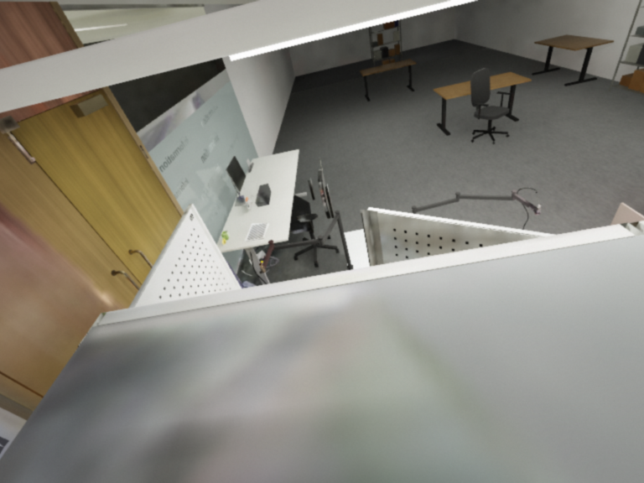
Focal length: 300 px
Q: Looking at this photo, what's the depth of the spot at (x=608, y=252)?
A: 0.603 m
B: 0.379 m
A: A: 0.603 m
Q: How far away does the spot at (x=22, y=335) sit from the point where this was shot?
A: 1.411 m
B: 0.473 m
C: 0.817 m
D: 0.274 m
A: A: 1.411 m
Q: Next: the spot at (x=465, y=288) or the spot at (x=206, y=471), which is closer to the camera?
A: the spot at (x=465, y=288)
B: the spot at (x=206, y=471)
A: B: the spot at (x=206, y=471)
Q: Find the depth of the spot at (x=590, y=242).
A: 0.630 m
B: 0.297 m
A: A: 0.630 m
